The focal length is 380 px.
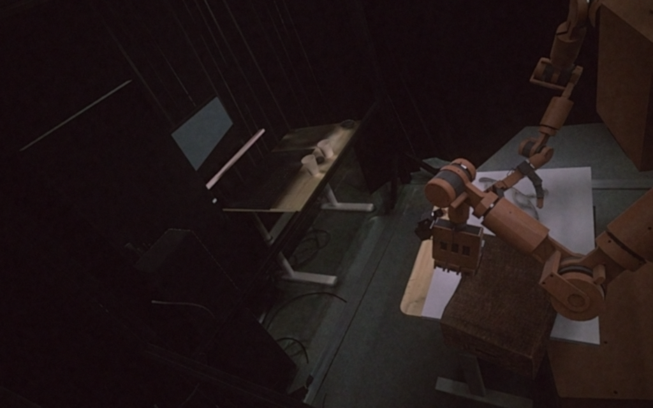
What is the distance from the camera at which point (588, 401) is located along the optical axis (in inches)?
49.65

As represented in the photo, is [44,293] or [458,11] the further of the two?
[458,11]

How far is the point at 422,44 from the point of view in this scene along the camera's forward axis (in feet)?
7.703

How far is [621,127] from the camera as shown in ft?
3.011

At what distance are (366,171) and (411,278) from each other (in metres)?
1.527

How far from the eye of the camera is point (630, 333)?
1347mm

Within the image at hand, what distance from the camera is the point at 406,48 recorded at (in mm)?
2464

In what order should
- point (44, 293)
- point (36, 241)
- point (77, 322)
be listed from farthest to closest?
point (77, 322)
point (44, 293)
point (36, 241)

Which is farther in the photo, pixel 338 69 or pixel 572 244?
pixel 338 69

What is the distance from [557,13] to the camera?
89.81 inches

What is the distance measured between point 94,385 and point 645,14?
5.785ft

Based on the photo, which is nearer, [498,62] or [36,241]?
[36,241]

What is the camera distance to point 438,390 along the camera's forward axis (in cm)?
171.7

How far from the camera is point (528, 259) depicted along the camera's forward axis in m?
1.189

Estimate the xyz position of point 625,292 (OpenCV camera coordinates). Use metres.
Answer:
(1.138, 0.339, 1.457)

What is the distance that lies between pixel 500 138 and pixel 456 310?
2.082 m

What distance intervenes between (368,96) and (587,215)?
1578mm

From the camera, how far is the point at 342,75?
246.4 centimetres

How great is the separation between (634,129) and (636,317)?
2.939 feet

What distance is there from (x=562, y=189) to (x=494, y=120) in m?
1.343

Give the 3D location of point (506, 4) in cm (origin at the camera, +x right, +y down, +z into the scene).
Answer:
(109.6, -122.1, 233.5)

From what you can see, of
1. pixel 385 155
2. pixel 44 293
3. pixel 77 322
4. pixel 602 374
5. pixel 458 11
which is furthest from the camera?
pixel 385 155

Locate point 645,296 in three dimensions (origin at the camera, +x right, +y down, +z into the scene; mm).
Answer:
(1185, 343, 1422)
